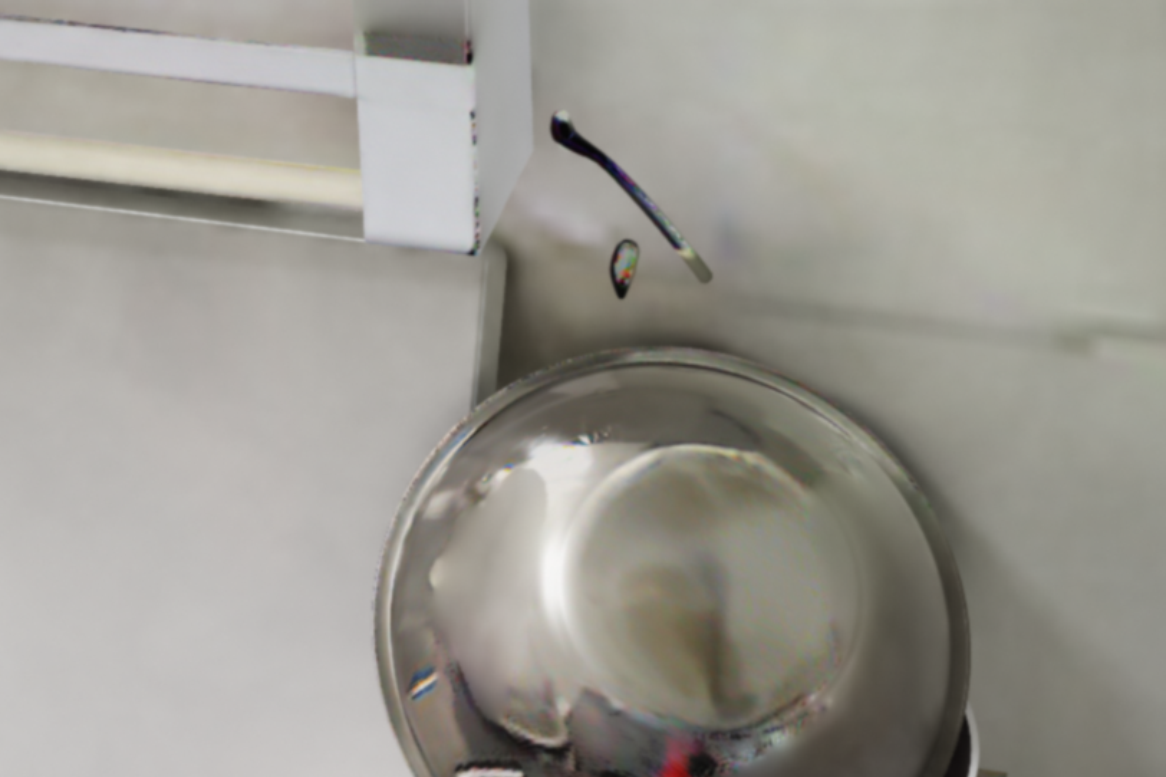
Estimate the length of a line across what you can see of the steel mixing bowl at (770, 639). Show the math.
Actual size: about 24.5 cm
Opposite edges: (372, 638), (970, 638)
Size in the image = 970 - 372 = 598 px
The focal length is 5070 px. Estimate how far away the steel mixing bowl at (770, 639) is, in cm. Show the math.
Distance from the camera = focal length * actual size / size in the image = 5070 * 24.5 / 598 = 207.7 cm
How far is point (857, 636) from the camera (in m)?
1.98
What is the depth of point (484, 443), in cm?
204.5
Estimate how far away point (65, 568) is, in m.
2.16
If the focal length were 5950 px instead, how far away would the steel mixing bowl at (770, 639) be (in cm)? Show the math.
Distance from the camera = focal length * actual size / size in the image = 5950 * 24.5 / 598 = 243.8 cm
